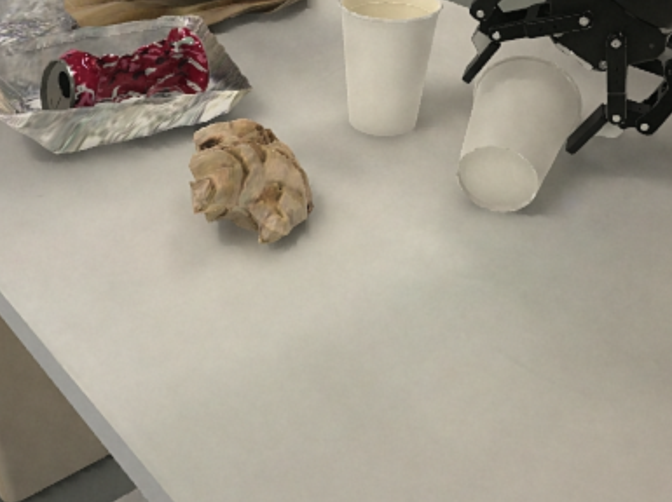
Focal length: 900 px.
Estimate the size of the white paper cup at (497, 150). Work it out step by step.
True size ≈ 12.1 cm
Opposite edges: (469, 200), (551, 61)
Apparent size = √((551 − 469)² + (200 − 61)²) = 161 px
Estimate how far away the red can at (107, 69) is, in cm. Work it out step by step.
True size ≈ 13.6 cm
Opposite edges: (42, 78), (209, 57)
Apparent size = √((209 − 42)² + (78 − 57)²) = 168 px
Depth = focal length × true size ÷ apparent size = 900 × 13.6 ÷ 168 = 72.9 cm
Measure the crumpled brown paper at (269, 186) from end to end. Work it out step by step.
True size ≈ 9.1 cm
Opposite edges: (192, 156), (313, 204)
Apparent size = √((313 − 192)² + (204 − 156)²) = 130 px
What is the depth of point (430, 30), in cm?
67.9
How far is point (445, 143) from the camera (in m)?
0.709
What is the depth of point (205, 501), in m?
0.416
